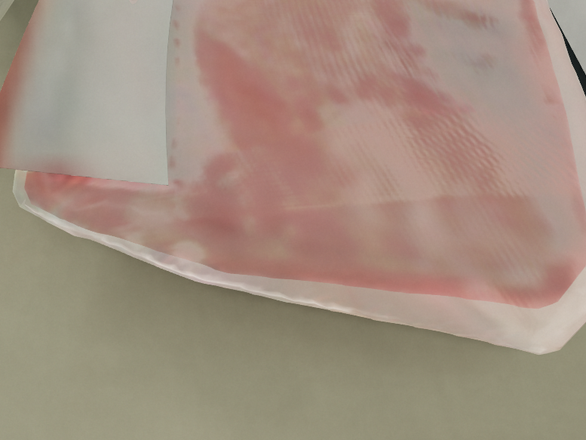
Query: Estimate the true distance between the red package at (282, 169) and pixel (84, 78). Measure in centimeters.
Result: About 7 centimeters.
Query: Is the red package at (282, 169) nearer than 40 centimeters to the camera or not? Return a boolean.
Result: True
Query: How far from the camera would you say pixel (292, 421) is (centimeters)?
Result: About 25 centimeters.
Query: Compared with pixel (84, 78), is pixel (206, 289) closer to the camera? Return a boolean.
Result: False
